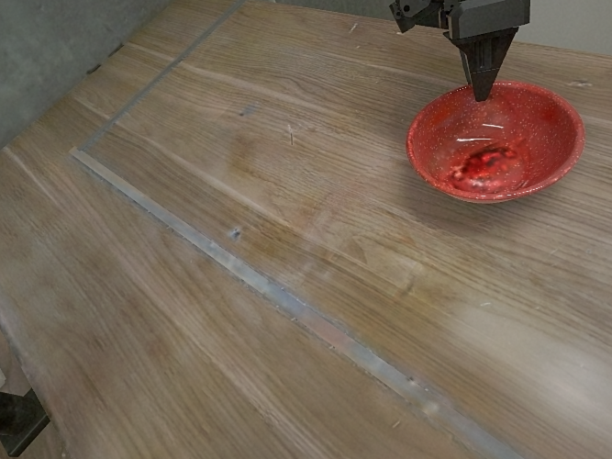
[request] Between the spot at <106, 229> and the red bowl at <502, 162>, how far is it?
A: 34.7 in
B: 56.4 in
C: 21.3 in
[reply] C
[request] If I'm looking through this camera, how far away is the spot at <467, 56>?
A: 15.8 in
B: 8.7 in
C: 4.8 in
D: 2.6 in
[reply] A
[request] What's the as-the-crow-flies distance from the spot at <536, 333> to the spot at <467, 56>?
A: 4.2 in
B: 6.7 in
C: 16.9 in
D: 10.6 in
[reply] D
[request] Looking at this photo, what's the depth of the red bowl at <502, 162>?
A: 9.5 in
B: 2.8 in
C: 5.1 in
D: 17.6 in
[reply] D
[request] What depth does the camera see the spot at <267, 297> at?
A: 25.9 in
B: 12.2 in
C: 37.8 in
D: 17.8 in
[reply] D
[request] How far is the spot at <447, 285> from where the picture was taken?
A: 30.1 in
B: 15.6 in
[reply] B
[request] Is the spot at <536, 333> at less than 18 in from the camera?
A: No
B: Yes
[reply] B
